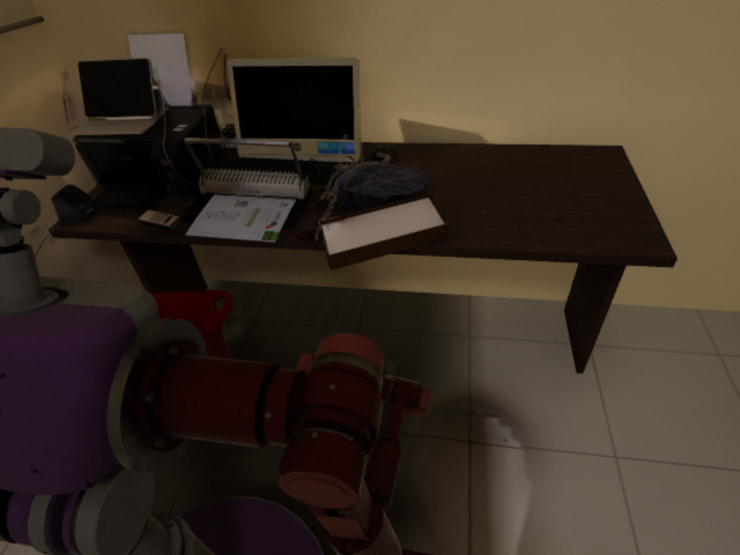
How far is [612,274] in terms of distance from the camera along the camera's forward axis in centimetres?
155.3

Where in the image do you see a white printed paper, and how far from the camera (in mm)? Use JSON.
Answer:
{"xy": [263, 228], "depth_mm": 1367}

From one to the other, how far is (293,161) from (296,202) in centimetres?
27.2

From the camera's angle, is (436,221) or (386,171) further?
(386,171)

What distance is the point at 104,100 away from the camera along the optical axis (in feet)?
5.241

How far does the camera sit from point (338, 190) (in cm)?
135.8

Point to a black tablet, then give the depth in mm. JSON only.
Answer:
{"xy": [128, 93], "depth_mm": 1583}

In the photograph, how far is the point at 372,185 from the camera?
1363 millimetres

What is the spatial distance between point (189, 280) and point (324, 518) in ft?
6.312

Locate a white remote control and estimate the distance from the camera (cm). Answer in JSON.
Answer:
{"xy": [148, 220], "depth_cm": 143.2}

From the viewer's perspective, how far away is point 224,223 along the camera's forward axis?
4.568 ft

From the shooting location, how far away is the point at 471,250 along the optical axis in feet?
4.161

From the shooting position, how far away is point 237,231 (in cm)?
136.3

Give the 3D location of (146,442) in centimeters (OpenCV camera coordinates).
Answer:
(-24.1, 17.7, 50.7)

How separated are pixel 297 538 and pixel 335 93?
132.9 centimetres

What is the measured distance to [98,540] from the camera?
0.587 m

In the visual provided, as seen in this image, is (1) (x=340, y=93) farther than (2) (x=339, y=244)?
Yes

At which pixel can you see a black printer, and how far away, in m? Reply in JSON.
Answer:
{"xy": [121, 168], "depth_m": 1.562}

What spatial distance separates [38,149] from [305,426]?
389 millimetres

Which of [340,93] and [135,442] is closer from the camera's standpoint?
[135,442]

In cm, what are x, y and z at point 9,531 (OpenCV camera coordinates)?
(-46.1, 32.5, 60.3)
